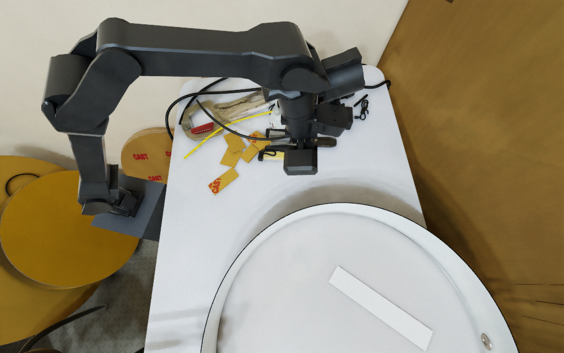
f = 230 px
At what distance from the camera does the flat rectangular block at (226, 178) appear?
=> It's roughly 58.6 cm from the lens.
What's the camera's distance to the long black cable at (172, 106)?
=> Somewhere near 68.1 cm.
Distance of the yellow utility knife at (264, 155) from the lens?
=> It's roughly 59.4 cm from the lens.
